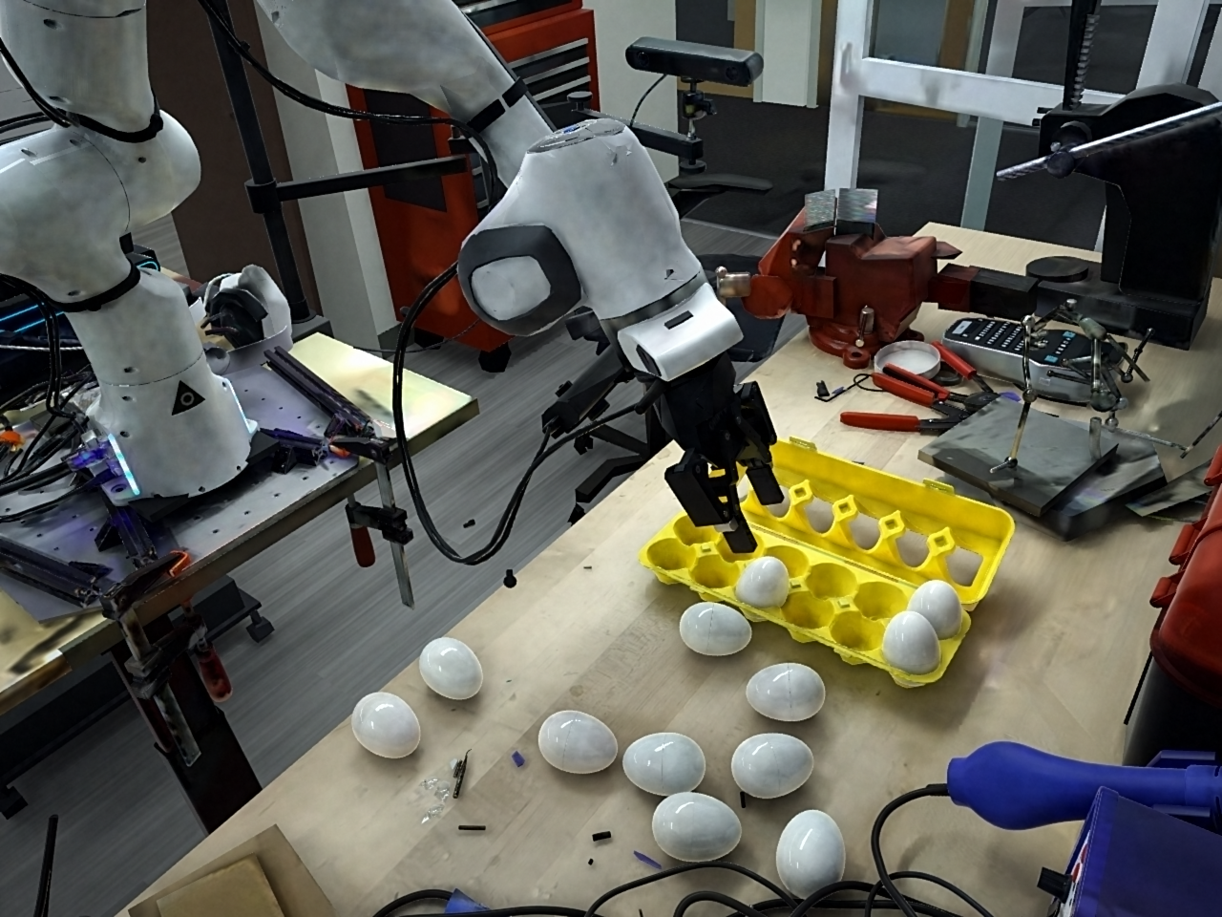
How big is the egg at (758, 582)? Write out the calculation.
Real span ≈ 4.6 cm
Edge pixels: (737, 582), (789, 582)
Apparent span = 789 − 737 = 52 px
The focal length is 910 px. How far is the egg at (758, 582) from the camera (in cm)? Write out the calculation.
Distance = focal length × real span / apparent span = 910 × 4.6 / 52 = 80.5 cm
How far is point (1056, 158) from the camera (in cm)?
110.3
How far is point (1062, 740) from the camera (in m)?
0.71
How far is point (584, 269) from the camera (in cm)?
66.0
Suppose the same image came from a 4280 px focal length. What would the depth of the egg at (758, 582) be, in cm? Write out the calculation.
Distance = focal length × real span / apparent span = 4280 × 4.6 / 52 = 378.6 cm
